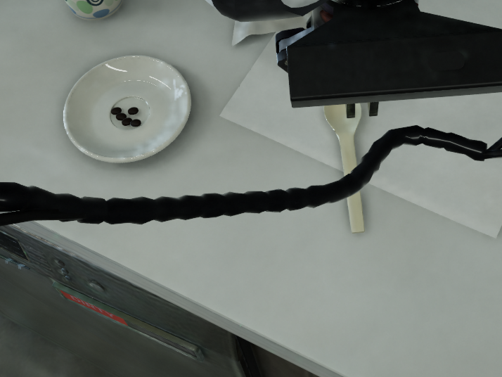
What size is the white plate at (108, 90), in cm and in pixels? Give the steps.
True size ≈ 12.0 cm
Edge pixels: (69, 137), (184, 80)
Size in the image = √((184 − 69)² + (137 − 80)²) = 128 px
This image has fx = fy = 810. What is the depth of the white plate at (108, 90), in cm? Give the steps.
Depth = focal length × true size / size in the image = 810 × 12.0 / 128 = 75.9 cm
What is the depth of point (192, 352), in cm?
82.3
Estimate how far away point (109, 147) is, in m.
0.753
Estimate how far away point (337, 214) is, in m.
0.716
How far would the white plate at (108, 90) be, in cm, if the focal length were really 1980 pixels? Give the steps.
Depth = focal length × true size / size in the image = 1980 × 12.0 / 128 = 185.6 cm
